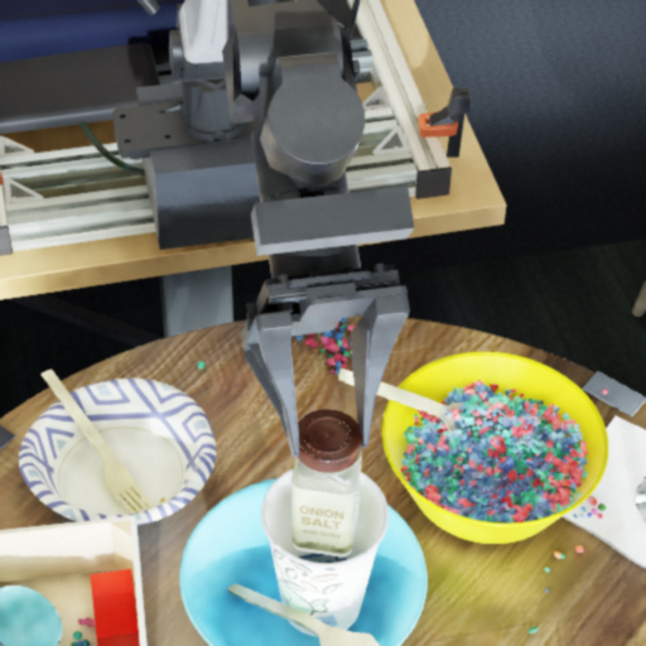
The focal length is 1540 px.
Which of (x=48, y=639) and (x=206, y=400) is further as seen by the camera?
(x=206, y=400)

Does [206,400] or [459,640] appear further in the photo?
[206,400]

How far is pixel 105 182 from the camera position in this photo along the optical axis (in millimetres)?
1682

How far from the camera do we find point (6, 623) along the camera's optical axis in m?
1.122

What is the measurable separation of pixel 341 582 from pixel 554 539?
21.9 cm

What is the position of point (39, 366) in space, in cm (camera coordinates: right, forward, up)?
(-50.0, 271.9, -7.7)

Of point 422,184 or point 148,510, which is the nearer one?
point 148,510

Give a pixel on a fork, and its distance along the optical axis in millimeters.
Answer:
(117, 480), 1223 millimeters

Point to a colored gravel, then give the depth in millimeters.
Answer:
[500,467], 1204 millimeters

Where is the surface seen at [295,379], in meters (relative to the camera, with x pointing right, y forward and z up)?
(-0.023, 1.318, -0.048)

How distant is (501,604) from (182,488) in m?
0.262

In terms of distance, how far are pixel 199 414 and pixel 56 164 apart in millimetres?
530

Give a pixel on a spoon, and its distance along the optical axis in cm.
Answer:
[305, 620], 109.8 cm

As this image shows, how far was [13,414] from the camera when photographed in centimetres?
128.1

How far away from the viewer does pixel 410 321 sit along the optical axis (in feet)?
4.493

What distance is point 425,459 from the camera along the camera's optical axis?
47.85 inches

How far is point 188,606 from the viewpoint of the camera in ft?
3.528

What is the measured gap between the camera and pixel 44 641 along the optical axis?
111.5 centimetres

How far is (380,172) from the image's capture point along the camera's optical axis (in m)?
1.664

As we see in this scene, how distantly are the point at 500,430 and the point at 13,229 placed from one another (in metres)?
0.617
